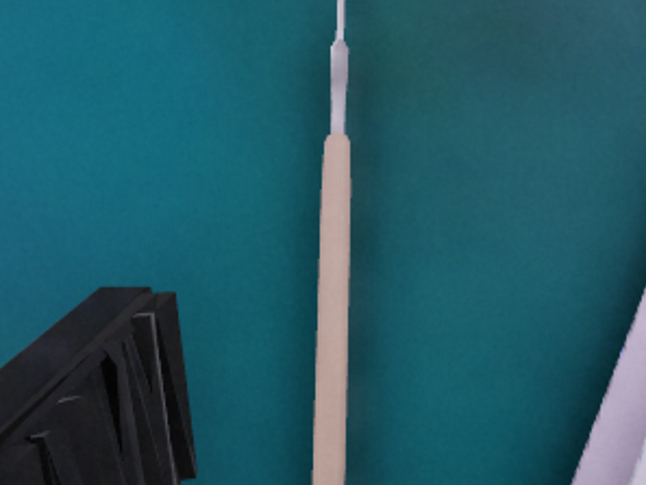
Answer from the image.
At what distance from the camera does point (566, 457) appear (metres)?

About 0.127 m.

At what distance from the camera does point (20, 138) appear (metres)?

About 0.176 m.

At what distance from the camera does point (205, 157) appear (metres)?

About 0.162 m.

